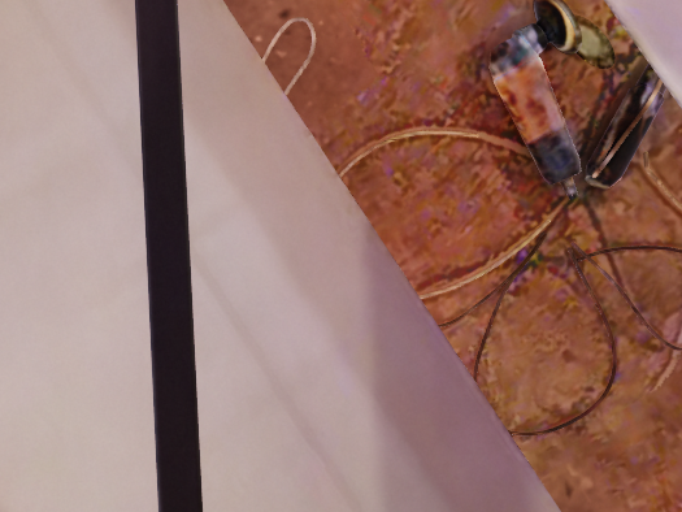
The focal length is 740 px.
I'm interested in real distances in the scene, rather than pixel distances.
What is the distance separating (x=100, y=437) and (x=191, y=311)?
13.0 cm

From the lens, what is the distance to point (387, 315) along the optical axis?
9.00 inches

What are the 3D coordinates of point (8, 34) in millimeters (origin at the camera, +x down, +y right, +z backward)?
(-67, -101, -213)

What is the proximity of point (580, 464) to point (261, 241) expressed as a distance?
104.7 cm

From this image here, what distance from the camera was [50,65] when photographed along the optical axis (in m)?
0.215

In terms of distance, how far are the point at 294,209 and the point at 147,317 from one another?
5.5 cm

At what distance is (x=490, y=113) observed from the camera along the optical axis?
1.189m

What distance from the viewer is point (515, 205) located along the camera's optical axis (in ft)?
3.873

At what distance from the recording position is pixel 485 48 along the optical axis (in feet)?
3.932

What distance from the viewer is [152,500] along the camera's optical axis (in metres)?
0.207

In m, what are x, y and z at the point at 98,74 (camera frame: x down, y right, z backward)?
(-0.055, -0.074, -0.218)

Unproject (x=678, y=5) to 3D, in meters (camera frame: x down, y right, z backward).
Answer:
(-0.068, 0.089, -0.233)

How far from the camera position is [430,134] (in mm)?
1165

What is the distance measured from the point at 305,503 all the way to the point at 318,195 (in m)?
0.091

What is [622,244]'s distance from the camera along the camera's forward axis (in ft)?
3.966

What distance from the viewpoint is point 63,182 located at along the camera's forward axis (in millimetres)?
212
